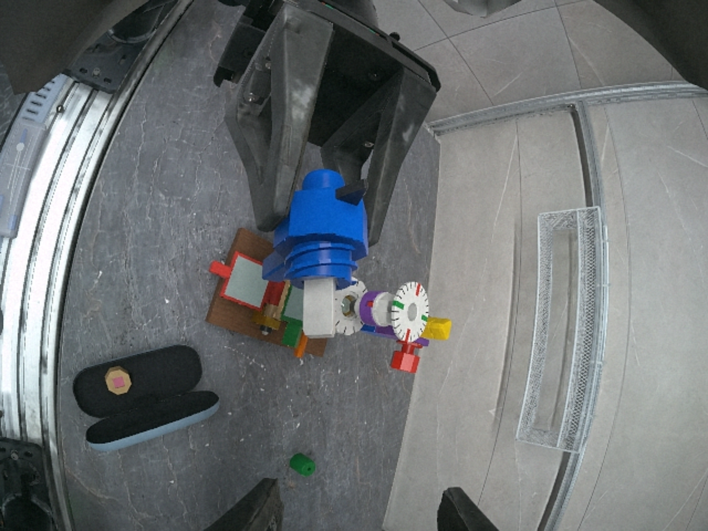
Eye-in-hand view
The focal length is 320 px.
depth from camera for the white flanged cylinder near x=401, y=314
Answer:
27.3 cm
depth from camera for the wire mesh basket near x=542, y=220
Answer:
54.5 cm
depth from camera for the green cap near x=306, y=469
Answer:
44.3 cm
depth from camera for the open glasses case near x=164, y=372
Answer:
32.5 cm
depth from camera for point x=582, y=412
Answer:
45.0 cm
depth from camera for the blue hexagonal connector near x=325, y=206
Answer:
9.4 cm
